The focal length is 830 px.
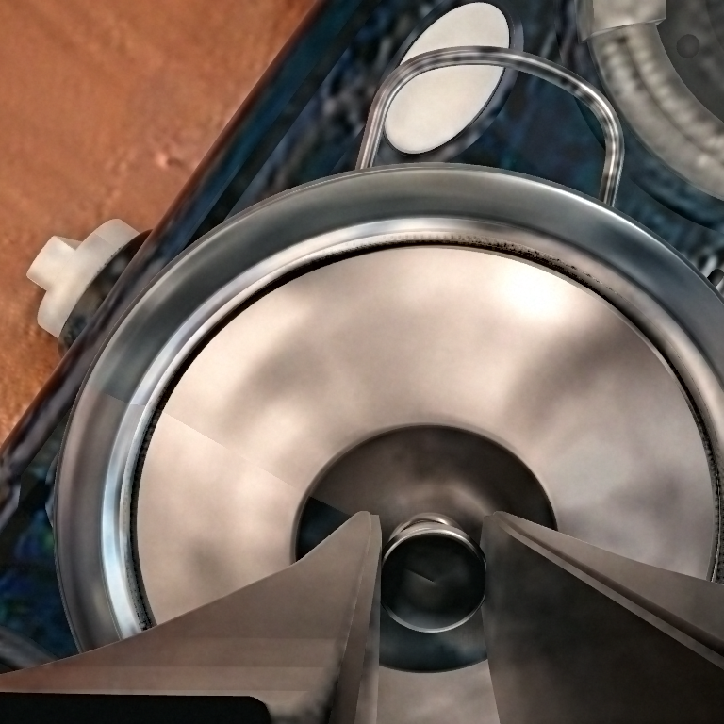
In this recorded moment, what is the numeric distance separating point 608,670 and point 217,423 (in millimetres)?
65

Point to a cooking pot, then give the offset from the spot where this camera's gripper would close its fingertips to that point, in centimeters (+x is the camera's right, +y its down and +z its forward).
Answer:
[415,70], offset (-0.1, -6.1, 0.5)

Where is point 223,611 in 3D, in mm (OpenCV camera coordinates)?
(-8, 15, 48)

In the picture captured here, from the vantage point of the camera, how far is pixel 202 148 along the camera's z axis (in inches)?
7.49

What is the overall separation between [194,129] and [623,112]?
3.76 inches

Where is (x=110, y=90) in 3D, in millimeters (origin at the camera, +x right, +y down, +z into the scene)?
(-57, -62, 188)

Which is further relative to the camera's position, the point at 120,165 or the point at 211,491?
the point at 120,165

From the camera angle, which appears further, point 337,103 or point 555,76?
point 337,103

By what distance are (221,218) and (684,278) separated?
3.24 inches

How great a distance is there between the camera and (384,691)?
0.11 m

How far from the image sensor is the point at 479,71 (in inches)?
5.68

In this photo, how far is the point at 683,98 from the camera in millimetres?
141

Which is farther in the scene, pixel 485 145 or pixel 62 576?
pixel 485 145

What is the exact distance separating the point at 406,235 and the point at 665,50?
7.0 centimetres

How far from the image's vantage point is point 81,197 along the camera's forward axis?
0.19 metres

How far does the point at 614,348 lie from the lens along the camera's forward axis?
0.11 meters

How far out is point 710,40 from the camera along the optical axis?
5.73 inches

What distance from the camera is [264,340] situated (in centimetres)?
10.7
